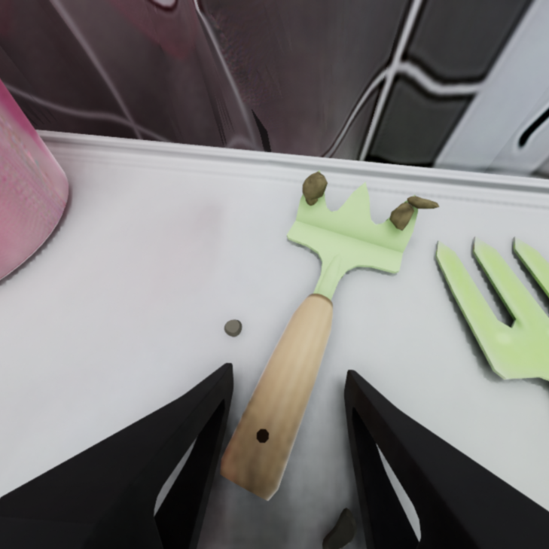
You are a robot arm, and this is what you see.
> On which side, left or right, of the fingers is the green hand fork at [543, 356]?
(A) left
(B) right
(B) right
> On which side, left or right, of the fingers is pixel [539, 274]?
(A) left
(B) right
(B) right
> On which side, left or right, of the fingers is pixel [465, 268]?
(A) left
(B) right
(B) right
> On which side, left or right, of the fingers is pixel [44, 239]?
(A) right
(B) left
(B) left
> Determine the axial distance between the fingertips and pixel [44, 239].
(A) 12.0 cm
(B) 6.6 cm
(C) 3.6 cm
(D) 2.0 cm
(B) 6.6 cm
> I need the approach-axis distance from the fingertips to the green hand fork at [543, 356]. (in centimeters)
1.5 cm
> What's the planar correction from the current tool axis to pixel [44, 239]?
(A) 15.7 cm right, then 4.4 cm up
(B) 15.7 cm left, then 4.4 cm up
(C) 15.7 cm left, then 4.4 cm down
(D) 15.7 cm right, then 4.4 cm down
(B) 15.7 cm left, then 4.4 cm up
